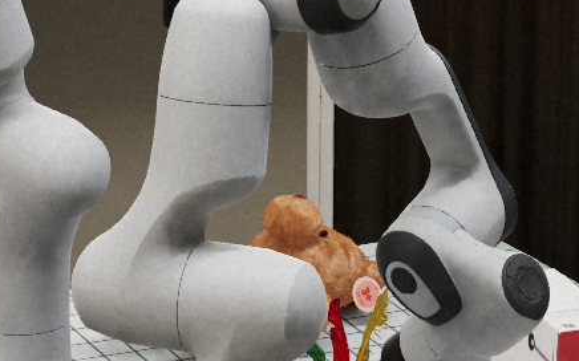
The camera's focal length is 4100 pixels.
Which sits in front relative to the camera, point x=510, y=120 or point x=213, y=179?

It looks like point x=213, y=179 is nearer.

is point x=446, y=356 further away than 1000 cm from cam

No.

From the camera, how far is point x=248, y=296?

About 392 cm.

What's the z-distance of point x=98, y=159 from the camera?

434 cm or so.

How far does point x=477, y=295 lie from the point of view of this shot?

I'd estimate 419 cm.

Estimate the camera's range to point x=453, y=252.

Roughly 419 cm from the viewpoint.

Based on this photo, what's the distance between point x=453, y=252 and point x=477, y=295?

Around 5 cm.

